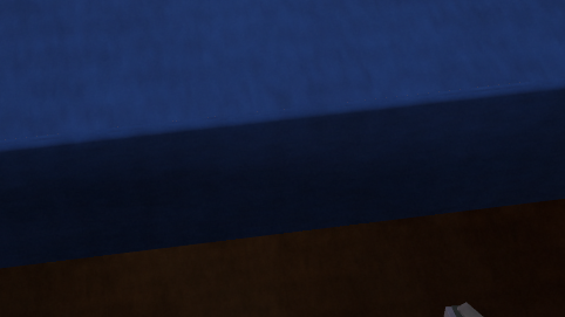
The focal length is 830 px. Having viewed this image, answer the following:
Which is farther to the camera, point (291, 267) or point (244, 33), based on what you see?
point (291, 267)

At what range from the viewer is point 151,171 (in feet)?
0.388

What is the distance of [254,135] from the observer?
0.115m

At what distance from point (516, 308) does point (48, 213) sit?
0.149 meters

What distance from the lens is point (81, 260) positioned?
22.9 centimetres

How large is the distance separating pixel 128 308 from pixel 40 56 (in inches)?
4.80

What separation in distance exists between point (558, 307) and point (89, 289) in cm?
12.7

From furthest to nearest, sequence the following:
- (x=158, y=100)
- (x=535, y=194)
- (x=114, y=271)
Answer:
(x=114, y=271) > (x=535, y=194) > (x=158, y=100)

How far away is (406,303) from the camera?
23.0cm

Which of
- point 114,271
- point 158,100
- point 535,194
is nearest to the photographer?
point 158,100

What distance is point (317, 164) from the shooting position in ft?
0.410

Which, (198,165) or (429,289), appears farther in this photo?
(429,289)

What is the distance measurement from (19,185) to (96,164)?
1.2cm

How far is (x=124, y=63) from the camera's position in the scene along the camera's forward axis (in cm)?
11.5

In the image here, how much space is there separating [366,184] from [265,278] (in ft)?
0.337

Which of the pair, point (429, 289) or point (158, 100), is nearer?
point (158, 100)

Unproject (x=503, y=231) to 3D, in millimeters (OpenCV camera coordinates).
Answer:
(63, 21, 243)

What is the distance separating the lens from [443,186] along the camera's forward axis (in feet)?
0.455

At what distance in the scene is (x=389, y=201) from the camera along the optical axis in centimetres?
14.0

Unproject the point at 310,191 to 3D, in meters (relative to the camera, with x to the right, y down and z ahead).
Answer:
(0.004, 0.005, 0.132)

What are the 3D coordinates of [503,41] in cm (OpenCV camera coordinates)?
(3.2, -1.7, 12.1)

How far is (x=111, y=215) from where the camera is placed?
0.419 ft
